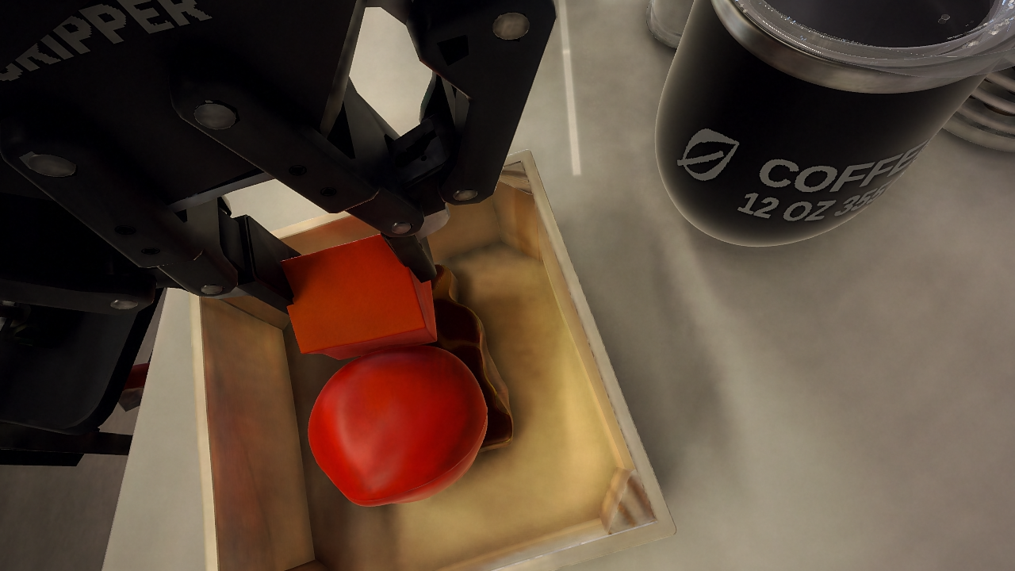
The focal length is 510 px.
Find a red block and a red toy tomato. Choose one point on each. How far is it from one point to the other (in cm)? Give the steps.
Red block: pixel (346, 296), depth ~ 15.8 cm
Red toy tomato: pixel (388, 400), depth ~ 16.0 cm
Difference across the image ~ 3.5 cm
Depth difference = 16.0 - 15.8 = 0.2 cm
Straight-line distance = sqrt(difference across the image**2 + depth difference**2) = sqrt(3.5**2 + 0.2**2) = 3.5 cm
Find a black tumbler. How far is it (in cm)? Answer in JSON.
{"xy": [733, 97], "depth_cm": 14.6}
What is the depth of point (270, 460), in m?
0.190
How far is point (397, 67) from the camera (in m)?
0.290
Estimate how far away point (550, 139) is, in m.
0.260
